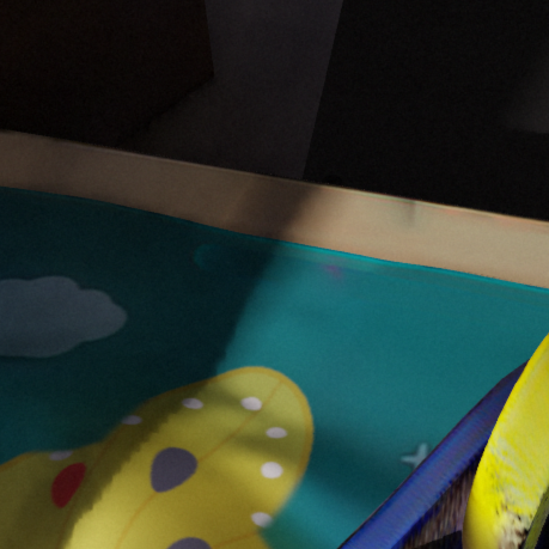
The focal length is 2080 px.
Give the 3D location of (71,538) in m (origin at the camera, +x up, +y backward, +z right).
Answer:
(-0.086, -0.675, -0.066)

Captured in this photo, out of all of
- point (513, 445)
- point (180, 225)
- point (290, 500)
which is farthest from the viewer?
point (180, 225)

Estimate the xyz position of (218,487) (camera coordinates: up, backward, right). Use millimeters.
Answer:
(-72, -705, -19)

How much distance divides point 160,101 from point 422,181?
23.43 inches

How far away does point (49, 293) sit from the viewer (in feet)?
2.597

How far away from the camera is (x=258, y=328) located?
0.774m

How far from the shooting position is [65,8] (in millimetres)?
1457

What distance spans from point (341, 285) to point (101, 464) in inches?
5.32

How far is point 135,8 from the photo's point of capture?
1516 millimetres

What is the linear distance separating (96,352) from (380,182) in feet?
0.963

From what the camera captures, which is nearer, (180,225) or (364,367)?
(364,367)

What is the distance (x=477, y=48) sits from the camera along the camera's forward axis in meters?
1.090

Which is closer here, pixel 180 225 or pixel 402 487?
pixel 402 487

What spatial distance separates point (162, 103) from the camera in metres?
1.597

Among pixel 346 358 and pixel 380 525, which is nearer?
pixel 380 525

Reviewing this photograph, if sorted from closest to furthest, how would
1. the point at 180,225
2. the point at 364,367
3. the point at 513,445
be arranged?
the point at 513,445
the point at 364,367
the point at 180,225

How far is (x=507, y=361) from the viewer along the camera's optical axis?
29.70 inches

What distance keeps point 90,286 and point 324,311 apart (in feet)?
0.299

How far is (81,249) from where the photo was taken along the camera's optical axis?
0.807 metres

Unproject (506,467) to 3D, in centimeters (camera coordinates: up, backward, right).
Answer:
(-5.3, -57.6, 6.4)

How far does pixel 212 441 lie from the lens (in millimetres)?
727

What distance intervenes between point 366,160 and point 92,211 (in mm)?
252

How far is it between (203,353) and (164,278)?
0.041 metres
